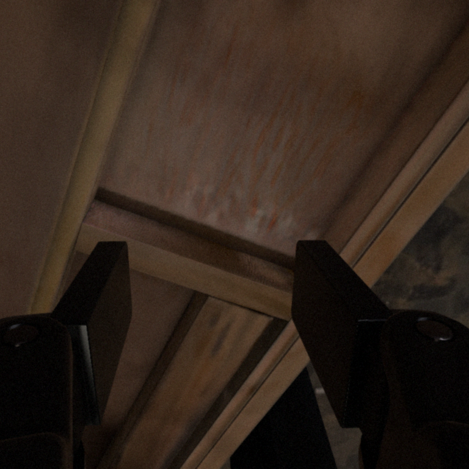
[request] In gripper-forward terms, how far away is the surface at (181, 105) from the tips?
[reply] The approach-axis offset between the TCP and the surface at (181, 105) is 17.1 centimeters.
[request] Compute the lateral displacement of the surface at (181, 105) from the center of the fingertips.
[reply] The left/right gap between the gripper fingers and the surface at (181, 105) measures 1.3 centimeters to the left.
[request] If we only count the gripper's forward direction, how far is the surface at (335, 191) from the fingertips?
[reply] The forward distance from the fingertips along the approach axis to the surface at (335, 191) is 18.0 centimeters.
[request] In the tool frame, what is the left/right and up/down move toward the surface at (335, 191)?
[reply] The sideways and vertical offset from the gripper's axis to the surface at (335, 191) is 9.4 centimeters to the right and 2.3 centimeters down.
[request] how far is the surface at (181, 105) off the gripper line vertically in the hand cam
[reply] In the eye-in-hand camera, the up/down gap between the gripper's aim and the surface at (181, 105) is 3.5 centimeters up.
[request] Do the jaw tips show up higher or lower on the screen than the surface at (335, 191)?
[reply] The jaw tips are lower in the image.
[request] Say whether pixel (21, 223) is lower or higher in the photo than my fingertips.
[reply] In the photo, pixel (21, 223) appears higher than the fingertips.
